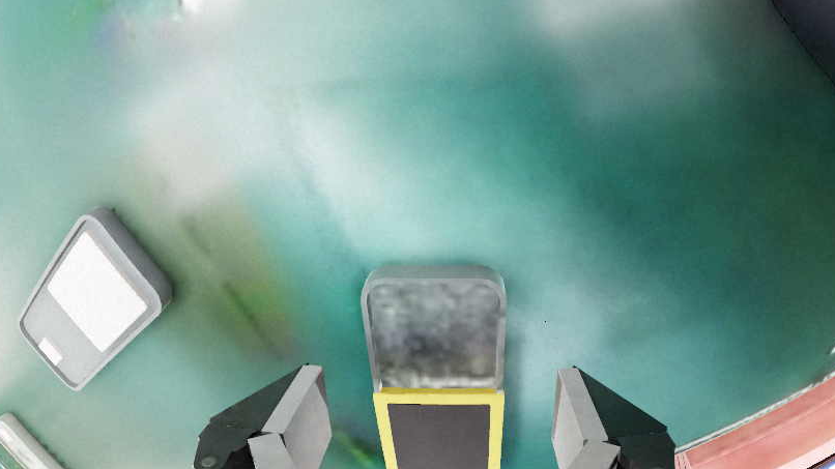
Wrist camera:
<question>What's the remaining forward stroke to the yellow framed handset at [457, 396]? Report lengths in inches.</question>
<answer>0.7 in.</answer>
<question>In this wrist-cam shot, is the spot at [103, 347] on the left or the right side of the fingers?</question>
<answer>Left.</answer>
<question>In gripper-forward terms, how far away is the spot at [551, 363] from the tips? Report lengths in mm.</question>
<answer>29 mm.</answer>
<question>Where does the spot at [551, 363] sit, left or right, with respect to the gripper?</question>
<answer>Right.</answer>
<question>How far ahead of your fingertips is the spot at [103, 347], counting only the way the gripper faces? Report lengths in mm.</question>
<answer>16 mm.</answer>
